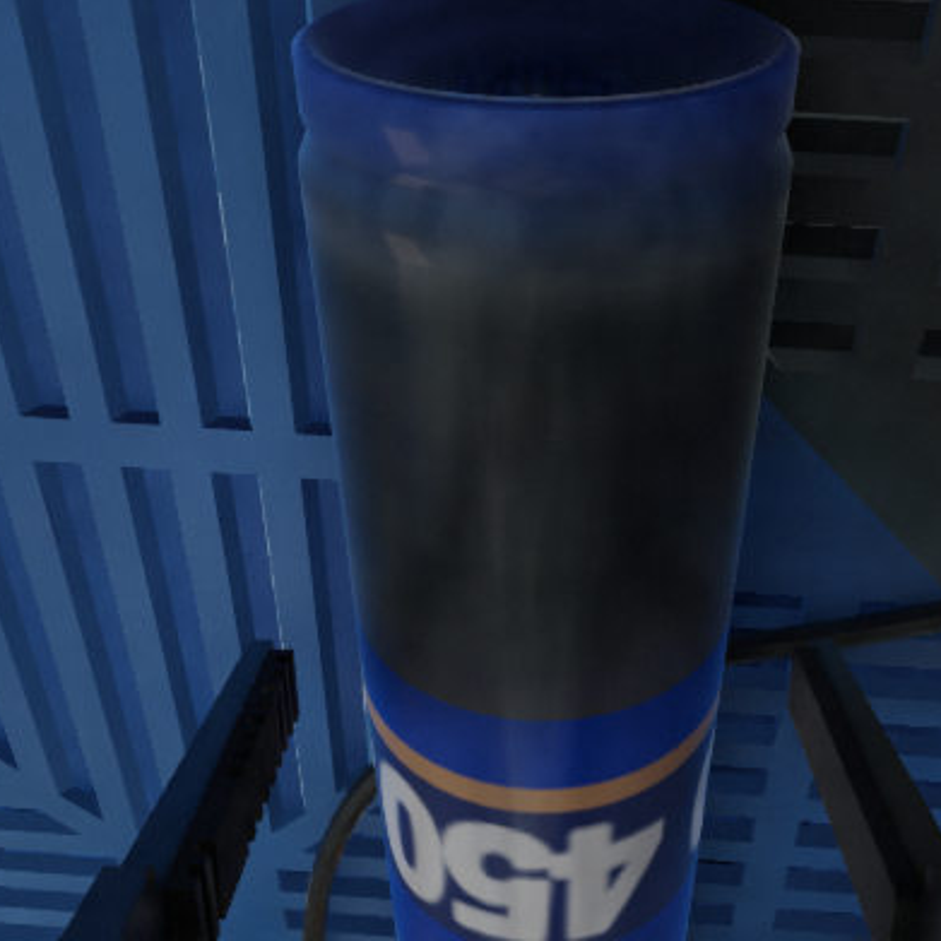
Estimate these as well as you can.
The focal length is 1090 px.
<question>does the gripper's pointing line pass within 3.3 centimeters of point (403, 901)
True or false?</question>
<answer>False.</answer>
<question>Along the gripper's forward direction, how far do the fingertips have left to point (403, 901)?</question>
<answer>I'd say 0.6 centimeters.</answer>
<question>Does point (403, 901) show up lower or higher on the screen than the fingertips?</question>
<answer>Point (403, 901) is lower in the image.</answer>
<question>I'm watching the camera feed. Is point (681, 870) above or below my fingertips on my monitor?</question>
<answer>In the image, point (681, 870) is below the fingertips.</answer>
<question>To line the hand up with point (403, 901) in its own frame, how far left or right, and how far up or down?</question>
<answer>You'd move 2.5 centimeters to the left and 5.1 centimeters down.</answer>
